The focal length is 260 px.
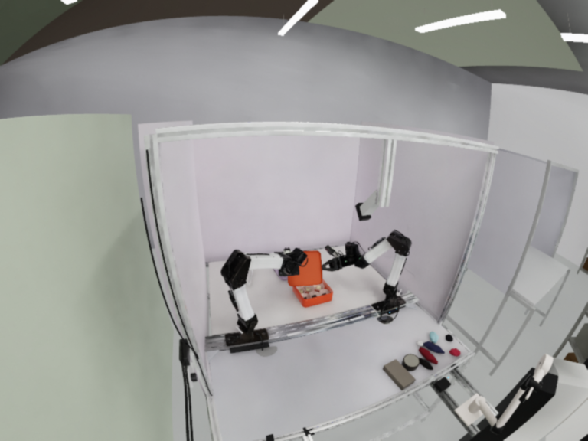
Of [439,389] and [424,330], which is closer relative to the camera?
[439,389]

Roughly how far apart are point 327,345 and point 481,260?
145.4 cm

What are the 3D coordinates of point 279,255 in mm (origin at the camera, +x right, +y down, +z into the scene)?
(-64, 148, 1098)

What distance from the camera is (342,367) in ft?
3.230

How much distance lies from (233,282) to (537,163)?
1.898m

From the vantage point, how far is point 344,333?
1181 mm

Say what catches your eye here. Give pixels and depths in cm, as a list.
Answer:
- grey-brown rectangular box [407, 380]: 86.0 cm
- orange box [317, 300]: 137.1 cm

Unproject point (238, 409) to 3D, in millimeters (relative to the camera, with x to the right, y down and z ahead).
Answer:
(-209, 709, 782)

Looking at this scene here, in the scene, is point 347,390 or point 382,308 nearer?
point 347,390

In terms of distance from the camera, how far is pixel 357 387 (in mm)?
883

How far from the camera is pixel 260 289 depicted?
1.507 metres

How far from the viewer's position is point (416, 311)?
129.9 cm

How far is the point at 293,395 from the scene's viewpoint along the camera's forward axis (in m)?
0.857

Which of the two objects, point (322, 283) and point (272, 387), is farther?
point (322, 283)

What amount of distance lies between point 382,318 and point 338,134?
1094mm

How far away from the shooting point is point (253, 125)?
0.518 metres

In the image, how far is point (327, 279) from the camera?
5.287 ft

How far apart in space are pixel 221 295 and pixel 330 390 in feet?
2.696
